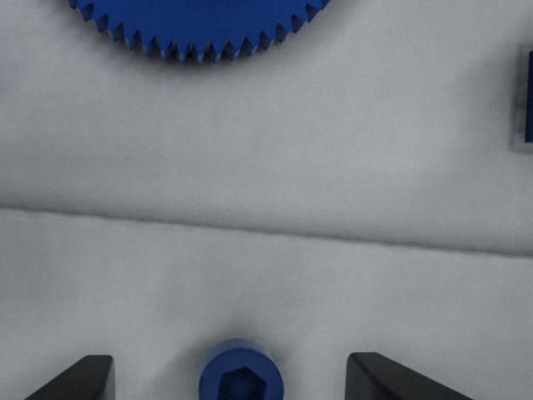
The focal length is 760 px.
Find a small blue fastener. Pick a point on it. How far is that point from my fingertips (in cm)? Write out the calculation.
Where the fingertips would meet: pixel (230, 389), depth ≈ 11.1 cm
Small blue fastener: pixel (257, 394), depth ≈ 11.6 cm
Ahead = object depth - fingertip depth = 11.6 - 11.1 = 0.5 cm
Right of the fingertips ≈ 0.5 cm
Down from the fingertips ≈ 0.2 cm
Distance = √(ahead² + right² + down²) = √(0.5² + 0.5² + 0.2²) = 0.7 cm
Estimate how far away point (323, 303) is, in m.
0.126
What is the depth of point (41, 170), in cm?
13.9
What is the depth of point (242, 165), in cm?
14.0
